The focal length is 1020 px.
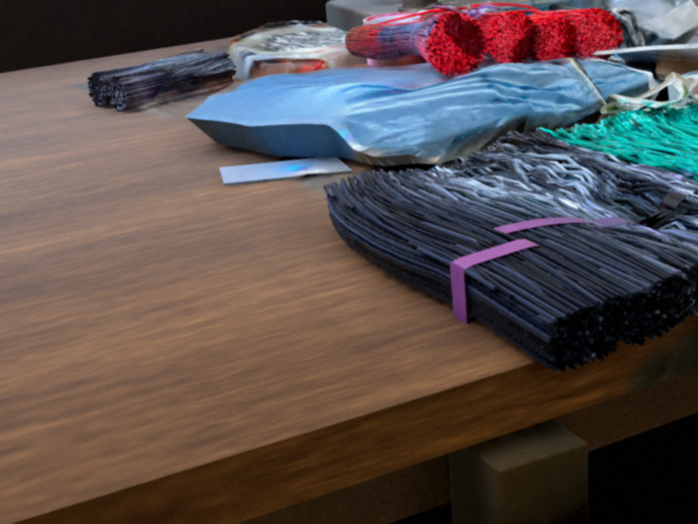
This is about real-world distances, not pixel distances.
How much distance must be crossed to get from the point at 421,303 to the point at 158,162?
17.17 inches

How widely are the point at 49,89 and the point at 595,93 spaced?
0.780m

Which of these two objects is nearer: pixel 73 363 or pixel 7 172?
pixel 73 363

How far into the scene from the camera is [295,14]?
66.55 inches

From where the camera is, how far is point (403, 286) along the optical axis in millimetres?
652

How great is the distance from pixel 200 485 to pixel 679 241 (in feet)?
1.004

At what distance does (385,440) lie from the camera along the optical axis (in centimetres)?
51.7

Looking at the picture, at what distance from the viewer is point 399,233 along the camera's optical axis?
63.9 centimetres

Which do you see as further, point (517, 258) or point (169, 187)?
point (169, 187)

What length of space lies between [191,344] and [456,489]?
0.174 metres

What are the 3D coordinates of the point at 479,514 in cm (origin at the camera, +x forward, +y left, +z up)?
(55.9, -7.1, -13.9)

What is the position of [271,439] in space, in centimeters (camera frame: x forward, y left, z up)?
(49.2, 3.8, -8.6)

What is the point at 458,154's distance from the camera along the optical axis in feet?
2.882

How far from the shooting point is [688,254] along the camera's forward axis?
0.560 meters

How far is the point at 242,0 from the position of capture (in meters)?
1.645

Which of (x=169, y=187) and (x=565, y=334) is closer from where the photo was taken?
(x=565, y=334)

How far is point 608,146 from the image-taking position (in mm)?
779
